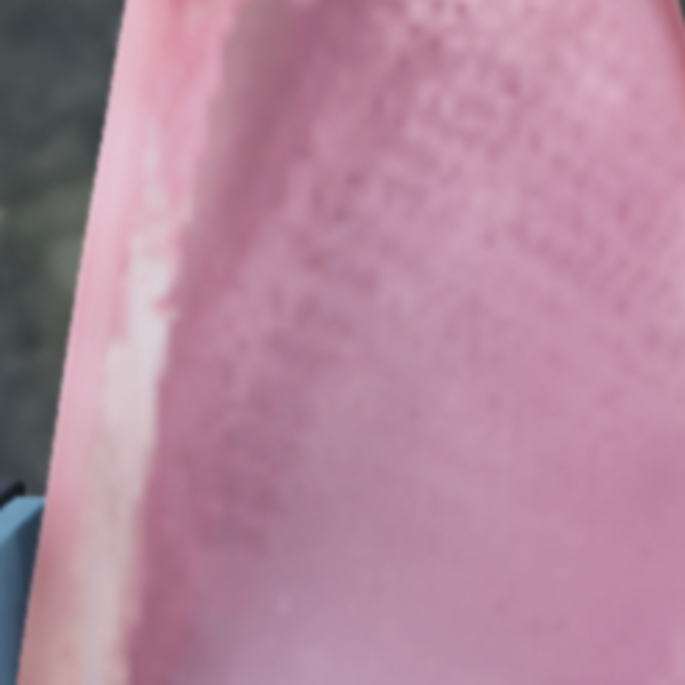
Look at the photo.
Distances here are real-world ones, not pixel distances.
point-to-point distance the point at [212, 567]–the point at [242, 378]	1.5 cm
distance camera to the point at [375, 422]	6.7 cm
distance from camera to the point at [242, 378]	6.6 cm
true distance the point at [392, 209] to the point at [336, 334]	1.0 cm
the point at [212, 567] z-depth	7.0 cm
